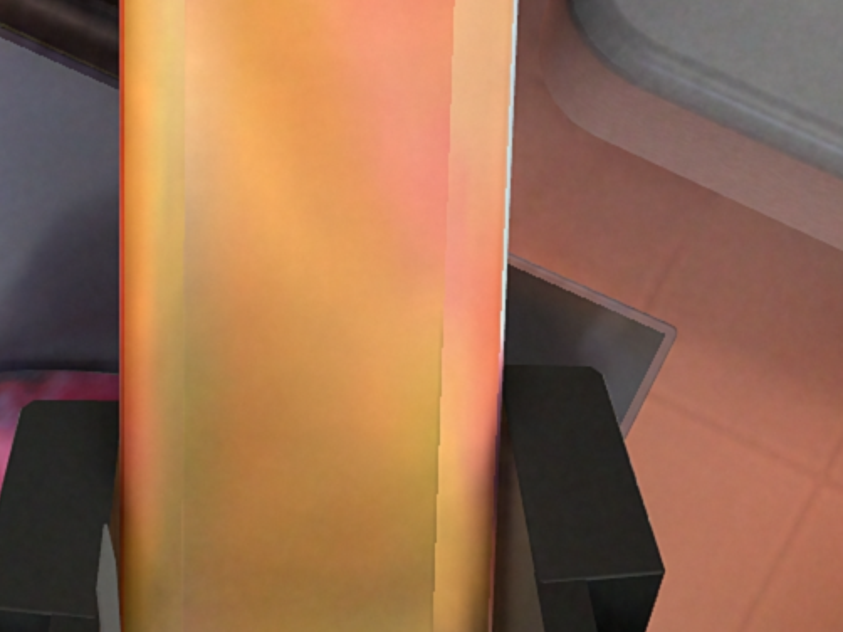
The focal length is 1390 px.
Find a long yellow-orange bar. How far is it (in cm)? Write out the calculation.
Location: (343, 259)
Edges: (119, 311), (505, 311)
Size in the image = 505 - 119 = 386 px
True size ~ 2.6 cm
Depth = focal length * true size / size in the image = 1390 * 2.6 / 386 = 9.4 cm
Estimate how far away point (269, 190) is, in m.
0.09
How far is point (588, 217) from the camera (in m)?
0.91
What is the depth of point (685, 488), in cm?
91.2
